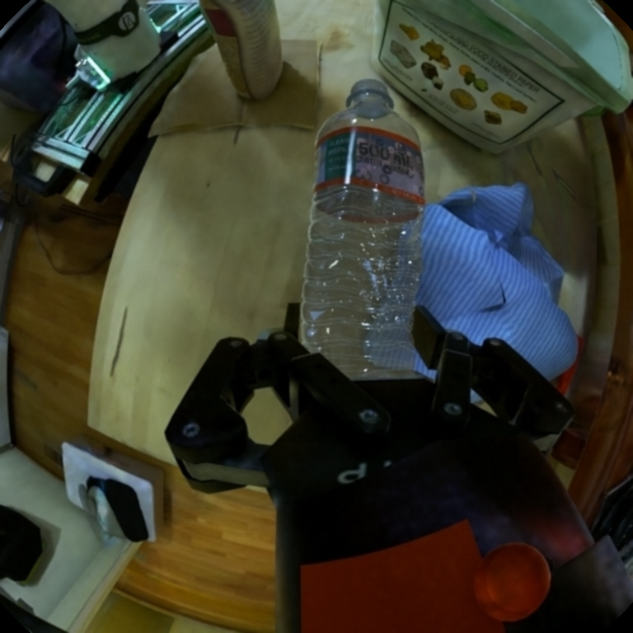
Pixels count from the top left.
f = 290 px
I need to know which is nearer the camera, the black rounded strip at x=117, y=491 or the flat brown sheet at x=297, y=70. Use a full sentence.
Answer:
Between the black rounded strip at x=117, y=491 and the flat brown sheet at x=297, y=70, the one more in the foreground is the flat brown sheet.
How far is the point at x=57, y=301 from where the picture was taken? Use a full sentence.
Answer:
In this image, the depth of the point at x=57, y=301 is roughly 110.1 centimeters.
Depth ordering question: the point at x=57, y=336 in front of the point at x=149, y=382 relative to the camera? Yes or no?
Answer:
No
Let me know how far beyond the point at x=227, y=483 the point at x=143, y=231 sits along the viewing direction. Use a full sentence.
Answer:
With the point at x=227, y=483 set to zero depth, the point at x=143, y=231 sits at 19.5 centimeters.
please estimate depth for the point at x=186, y=197
Use a full sentence.
Answer:
The estimated depth of the point at x=186, y=197 from the camera is 27.7 centimeters.
What's the camera's distance to the point at x=213, y=500? Use a full sentence.
Answer:
Along the camera's viewing axis, the point at x=213, y=500 is 115.6 centimeters out.
Compute the norm of the vector from the flat brown sheet at x=297, y=70 to the point at x=213, y=500. Use a full sentence.
Answer:
Going straight from the flat brown sheet at x=297, y=70 to the point at x=213, y=500 covers 155.2 centimeters.
